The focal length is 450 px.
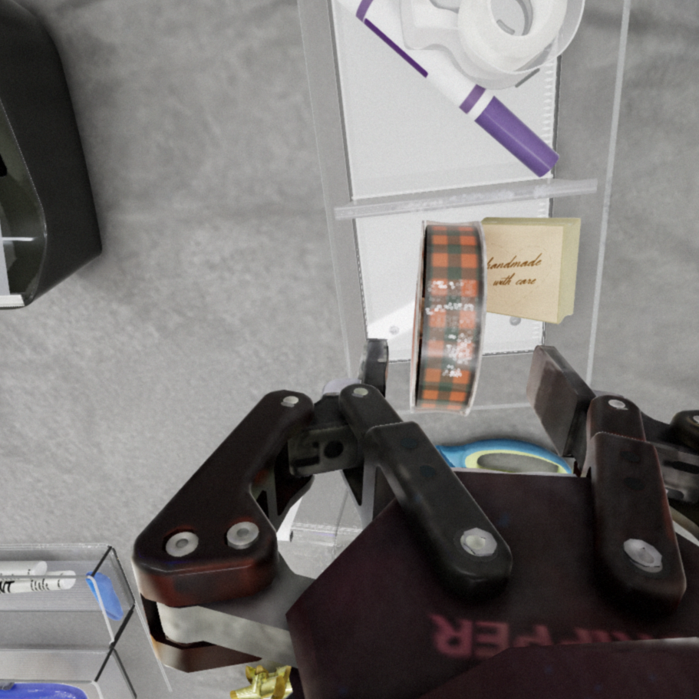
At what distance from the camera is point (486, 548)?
0.228 ft

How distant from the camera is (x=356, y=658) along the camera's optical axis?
0.060 meters

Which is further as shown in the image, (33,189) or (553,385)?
(33,189)

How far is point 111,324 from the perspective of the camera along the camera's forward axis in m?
0.307

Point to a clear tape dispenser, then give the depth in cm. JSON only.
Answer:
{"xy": [468, 23], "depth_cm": 19.8}

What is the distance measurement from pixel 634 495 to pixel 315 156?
0.231 m

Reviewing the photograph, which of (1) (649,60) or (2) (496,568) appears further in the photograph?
(1) (649,60)

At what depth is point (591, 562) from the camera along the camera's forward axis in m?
0.074

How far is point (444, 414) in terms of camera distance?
12.33 inches

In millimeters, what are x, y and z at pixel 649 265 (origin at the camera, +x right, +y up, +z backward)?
(176, 49, -257)

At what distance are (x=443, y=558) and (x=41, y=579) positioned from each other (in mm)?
453

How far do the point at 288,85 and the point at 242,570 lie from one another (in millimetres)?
244

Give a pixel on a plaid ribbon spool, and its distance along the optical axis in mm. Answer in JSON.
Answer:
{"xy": [455, 357], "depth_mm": 184}

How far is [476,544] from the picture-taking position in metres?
0.070

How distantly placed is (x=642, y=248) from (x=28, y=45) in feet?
1.108

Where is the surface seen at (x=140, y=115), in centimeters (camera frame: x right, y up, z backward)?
(-11.6, 13.0, -25.1)

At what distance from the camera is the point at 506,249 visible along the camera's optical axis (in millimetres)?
231

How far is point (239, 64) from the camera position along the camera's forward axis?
0.237 meters
